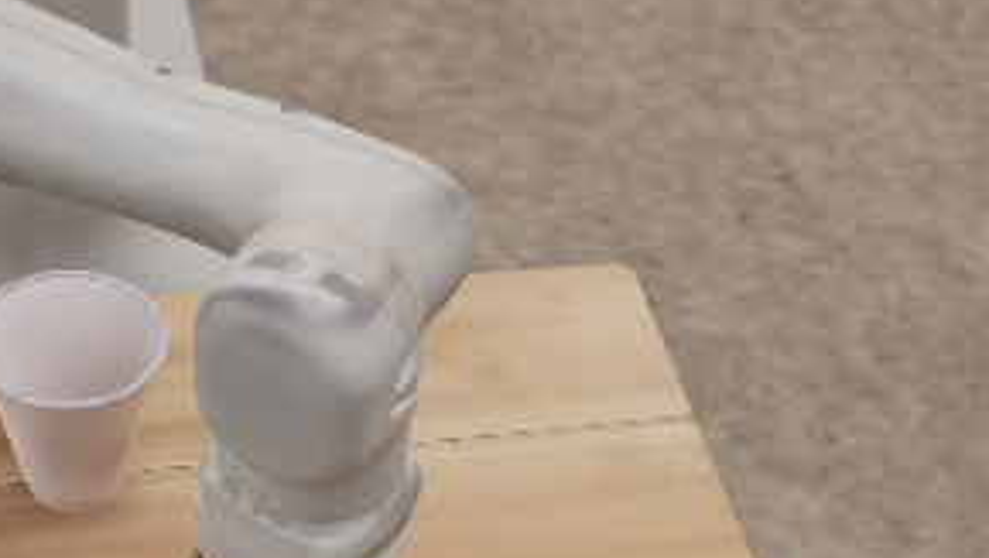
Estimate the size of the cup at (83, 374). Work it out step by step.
Real size ≈ 11.9 cm
Edges: (36, 273), (126, 465)
Apparent size = √((126 - 36)² + (465 - 273)²) = 212 px
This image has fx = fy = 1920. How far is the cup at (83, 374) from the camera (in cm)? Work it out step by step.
Depth = focal length × real size / apparent size = 1920 × 11.9 / 212 = 107.8 cm
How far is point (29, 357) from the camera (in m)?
1.088
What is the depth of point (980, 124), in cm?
232.6
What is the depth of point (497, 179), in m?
2.079
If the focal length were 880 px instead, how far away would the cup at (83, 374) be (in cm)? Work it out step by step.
Depth = focal length × real size / apparent size = 880 × 11.9 / 212 = 49.4 cm
